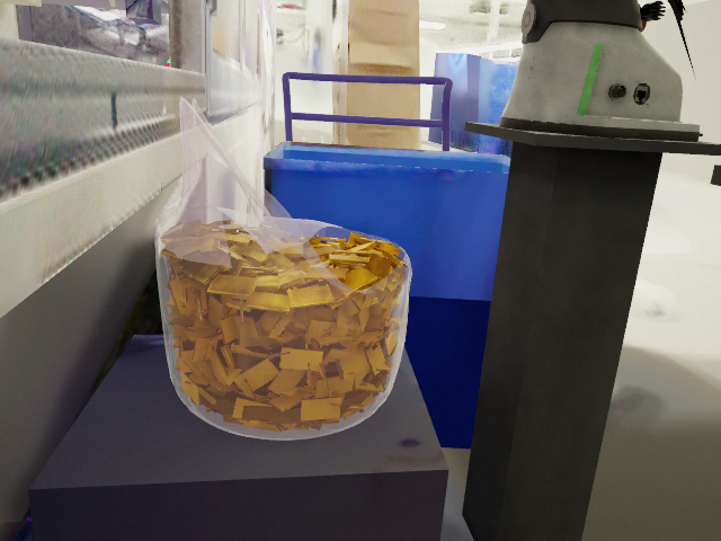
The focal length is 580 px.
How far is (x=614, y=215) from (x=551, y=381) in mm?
223

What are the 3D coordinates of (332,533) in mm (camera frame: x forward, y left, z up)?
(543, 26, -245)

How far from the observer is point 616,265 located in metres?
0.717

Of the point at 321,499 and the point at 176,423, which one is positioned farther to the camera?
the point at 176,423

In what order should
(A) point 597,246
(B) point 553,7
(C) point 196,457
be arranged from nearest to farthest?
(C) point 196,457 < (B) point 553,7 < (A) point 597,246

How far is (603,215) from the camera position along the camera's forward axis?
2.278 ft

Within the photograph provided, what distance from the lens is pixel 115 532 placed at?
0.505 metres

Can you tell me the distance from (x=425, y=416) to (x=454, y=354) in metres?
0.462

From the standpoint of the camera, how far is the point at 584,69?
622mm

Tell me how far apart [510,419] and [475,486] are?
0.181 meters

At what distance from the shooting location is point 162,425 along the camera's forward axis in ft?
1.910

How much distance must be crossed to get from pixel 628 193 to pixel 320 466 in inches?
18.57

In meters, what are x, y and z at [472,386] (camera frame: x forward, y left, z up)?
(1.100, -0.211, -0.218)

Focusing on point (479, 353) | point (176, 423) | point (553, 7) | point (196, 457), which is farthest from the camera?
point (479, 353)

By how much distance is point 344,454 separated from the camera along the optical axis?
554mm

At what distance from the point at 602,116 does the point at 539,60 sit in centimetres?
9.4

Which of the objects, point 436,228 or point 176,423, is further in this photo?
point 436,228

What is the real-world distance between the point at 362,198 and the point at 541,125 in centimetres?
39.5

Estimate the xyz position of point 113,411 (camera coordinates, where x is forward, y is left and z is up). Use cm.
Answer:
(60.0, 25.4, -14.5)

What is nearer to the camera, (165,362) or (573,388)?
(165,362)

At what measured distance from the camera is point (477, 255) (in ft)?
3.342

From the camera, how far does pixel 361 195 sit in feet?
3.237

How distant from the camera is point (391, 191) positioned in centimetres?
98.4
